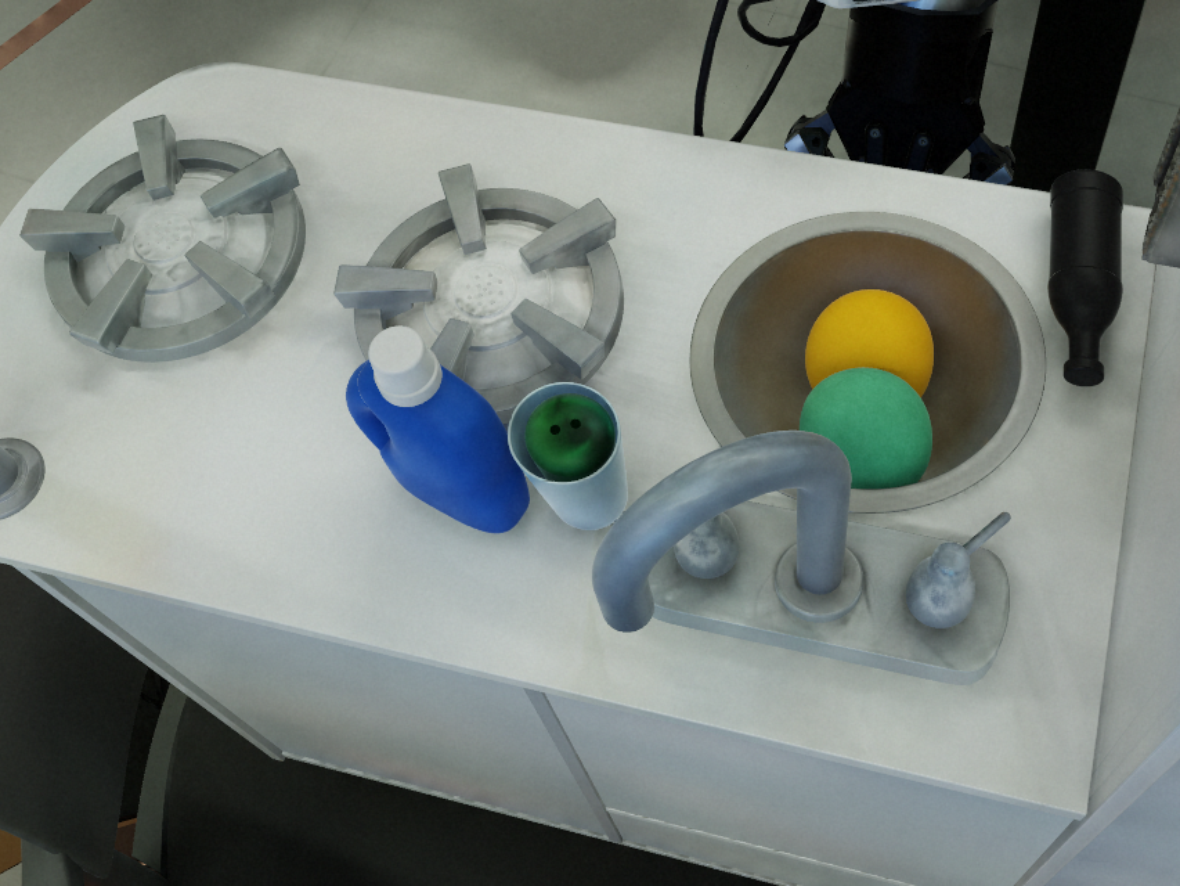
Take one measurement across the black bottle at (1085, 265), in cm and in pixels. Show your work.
Actual span: about 3.2 cm
Edges: (1050, 265), (1121, 265)
Span in pixels = 1121 - 1050 = 71 px
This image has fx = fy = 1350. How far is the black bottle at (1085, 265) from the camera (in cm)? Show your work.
Depth = focal length * actual span / span in pixels = 1350 * 3.2 / 71 = 60.8 cm
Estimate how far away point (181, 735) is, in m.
1.01
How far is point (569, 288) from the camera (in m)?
0.65
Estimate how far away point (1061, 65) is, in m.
1.13
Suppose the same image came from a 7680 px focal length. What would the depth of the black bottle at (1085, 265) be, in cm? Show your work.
Depth = focal length * actual span / span in pixels = 7680 * 3.2 / 71 = 346.1 cm
